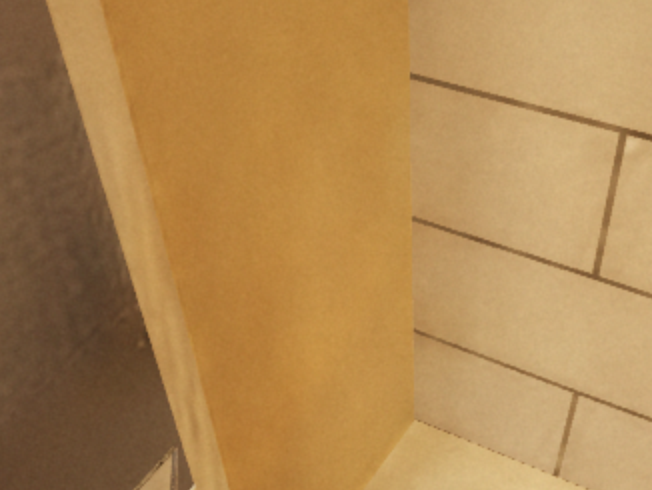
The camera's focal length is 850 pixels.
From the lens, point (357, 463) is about 22.1 cm away.
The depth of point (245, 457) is 17.1 cm.
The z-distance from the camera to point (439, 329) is 22.0 cm.
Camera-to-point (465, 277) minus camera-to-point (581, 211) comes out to 2.9 cm.
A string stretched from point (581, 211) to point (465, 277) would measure 3.9 cm.
